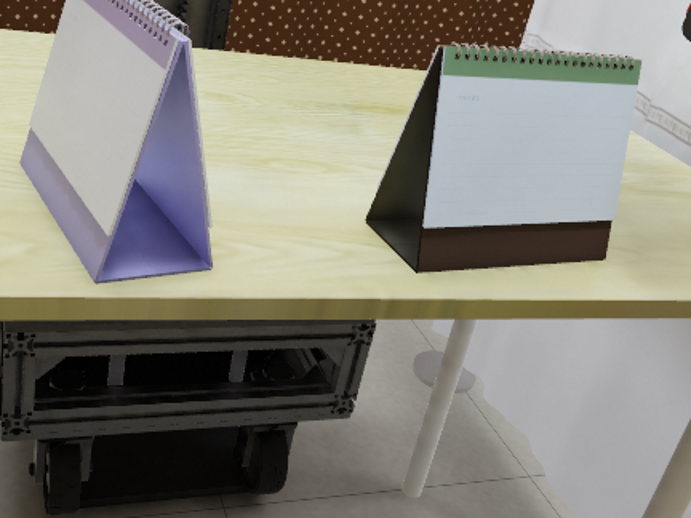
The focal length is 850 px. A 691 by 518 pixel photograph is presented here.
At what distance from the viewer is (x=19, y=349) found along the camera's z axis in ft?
3.43

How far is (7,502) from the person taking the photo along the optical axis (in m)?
1.30

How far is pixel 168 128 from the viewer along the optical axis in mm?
566

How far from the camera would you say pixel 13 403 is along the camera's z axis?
108.2 centimetres

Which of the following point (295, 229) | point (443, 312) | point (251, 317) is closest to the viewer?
point (251, 317)

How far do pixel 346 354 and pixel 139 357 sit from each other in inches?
13.04

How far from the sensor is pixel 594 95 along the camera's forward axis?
679 millimetres

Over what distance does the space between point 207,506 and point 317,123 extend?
0.76 meters

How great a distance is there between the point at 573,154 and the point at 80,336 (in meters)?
0.67

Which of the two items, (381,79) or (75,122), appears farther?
(381,79)

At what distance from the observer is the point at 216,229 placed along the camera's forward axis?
2.106 feet

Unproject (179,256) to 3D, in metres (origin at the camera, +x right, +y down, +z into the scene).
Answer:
(-0.116, -0.002, 0.589)

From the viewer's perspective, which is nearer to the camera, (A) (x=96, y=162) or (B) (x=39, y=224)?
(A) (x=96, y=162)

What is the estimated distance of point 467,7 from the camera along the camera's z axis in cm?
253.9

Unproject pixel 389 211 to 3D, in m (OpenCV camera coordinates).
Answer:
(0.036, -0.039, 0.710)

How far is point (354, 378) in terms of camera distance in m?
1.28

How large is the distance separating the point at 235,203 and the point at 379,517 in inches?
36.32
